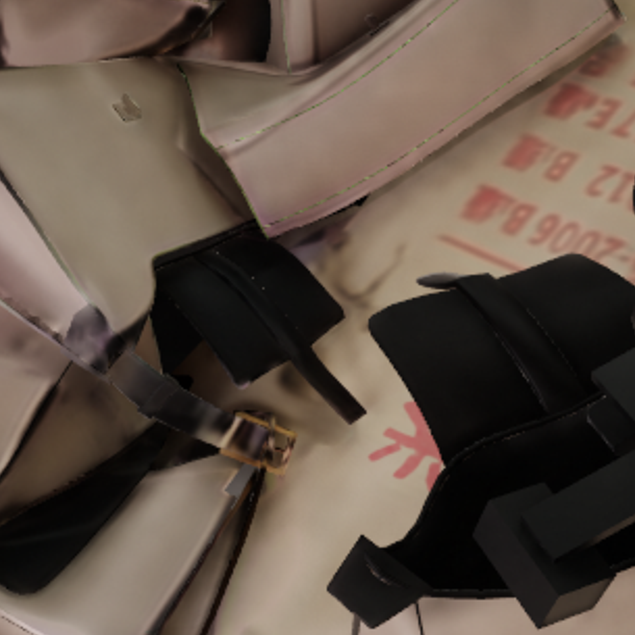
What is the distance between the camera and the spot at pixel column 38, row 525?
About 595 mm
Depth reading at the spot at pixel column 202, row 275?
About 648 mm
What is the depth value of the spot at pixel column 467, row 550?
About 553 mm
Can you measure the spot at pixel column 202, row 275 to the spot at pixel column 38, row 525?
About 181 mm
